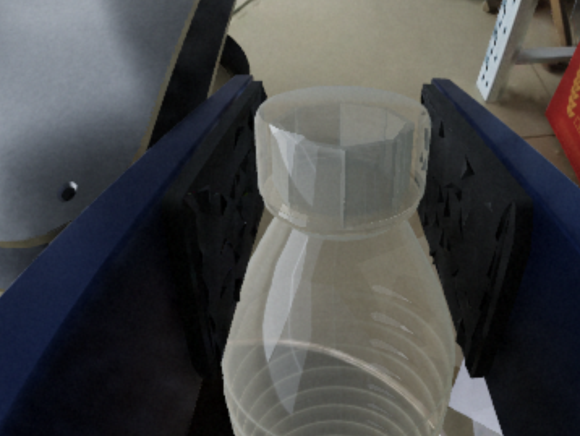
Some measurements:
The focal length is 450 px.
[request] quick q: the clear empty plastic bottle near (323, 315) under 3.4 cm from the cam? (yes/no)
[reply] no
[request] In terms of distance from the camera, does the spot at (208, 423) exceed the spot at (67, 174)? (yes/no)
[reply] yes
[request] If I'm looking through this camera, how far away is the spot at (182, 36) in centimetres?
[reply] 29.1 cm
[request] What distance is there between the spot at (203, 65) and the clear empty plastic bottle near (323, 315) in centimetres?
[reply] 36.0 cm
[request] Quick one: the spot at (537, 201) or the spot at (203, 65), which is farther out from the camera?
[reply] the spot at (203, 65)
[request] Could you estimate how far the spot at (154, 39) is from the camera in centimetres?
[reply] 28.6 cm
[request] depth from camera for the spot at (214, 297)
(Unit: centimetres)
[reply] 5.2 cm
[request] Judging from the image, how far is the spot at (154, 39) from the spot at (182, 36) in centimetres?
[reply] 2.0 cm
